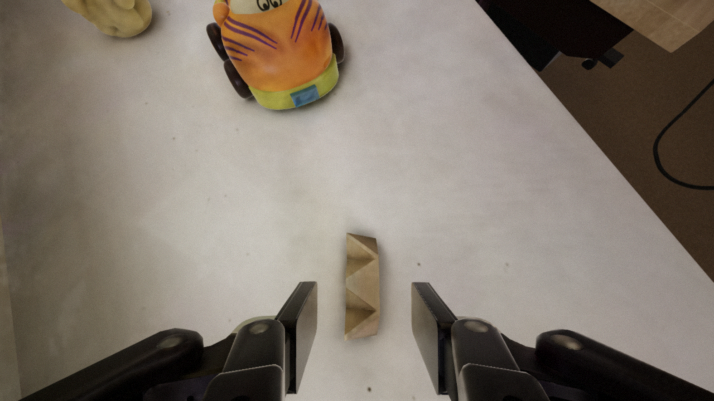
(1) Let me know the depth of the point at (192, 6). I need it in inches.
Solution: 10.2 in
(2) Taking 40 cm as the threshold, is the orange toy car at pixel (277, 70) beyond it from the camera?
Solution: No
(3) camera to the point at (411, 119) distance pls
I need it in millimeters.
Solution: 222 mm
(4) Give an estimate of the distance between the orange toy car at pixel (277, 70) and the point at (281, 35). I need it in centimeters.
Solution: 2.2 cm
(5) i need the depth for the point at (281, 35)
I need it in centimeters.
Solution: 17.8 cm
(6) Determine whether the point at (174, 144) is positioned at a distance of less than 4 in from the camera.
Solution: No
